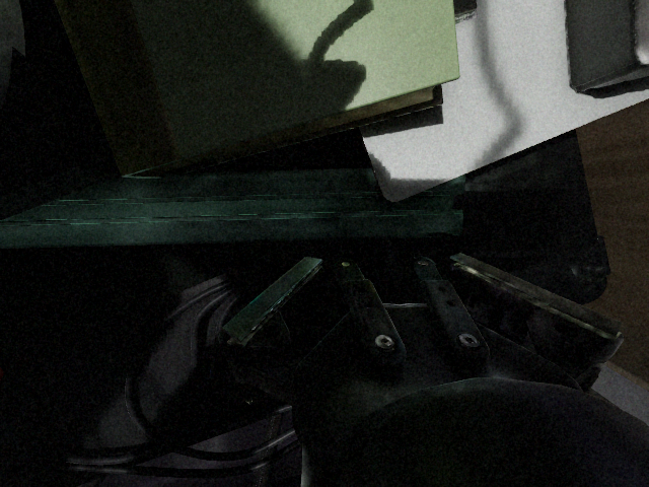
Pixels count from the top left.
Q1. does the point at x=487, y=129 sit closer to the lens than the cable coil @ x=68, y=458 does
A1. Yes

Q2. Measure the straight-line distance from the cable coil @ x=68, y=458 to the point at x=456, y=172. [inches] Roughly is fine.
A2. 14 inches

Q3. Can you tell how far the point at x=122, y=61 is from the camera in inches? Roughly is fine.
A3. 4 inches

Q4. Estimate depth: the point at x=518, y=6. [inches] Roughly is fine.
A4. 4 inches

